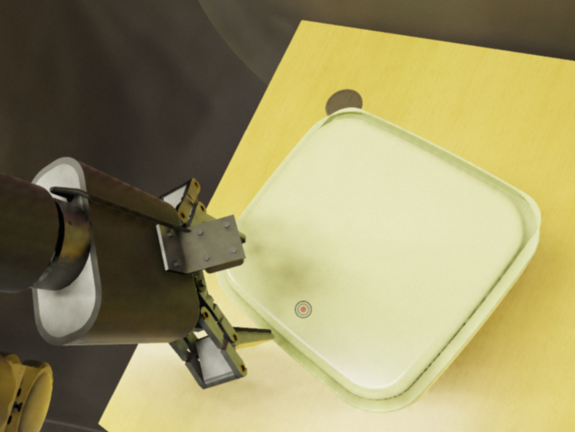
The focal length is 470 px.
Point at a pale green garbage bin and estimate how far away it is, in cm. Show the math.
Location: (370, 194)
Endpoints: (291, 357), (454, 153)
Apparent size = √((454 − 291)² + (357 − 153)²) = 261 px
Actual size ≈ 22.0 cm
Distance = focal length × actual size / apparent size = 470 × 22.0 / 261 = 39.6 cm
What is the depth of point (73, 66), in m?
0.828
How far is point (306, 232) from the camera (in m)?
0.407
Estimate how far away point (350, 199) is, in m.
0.400
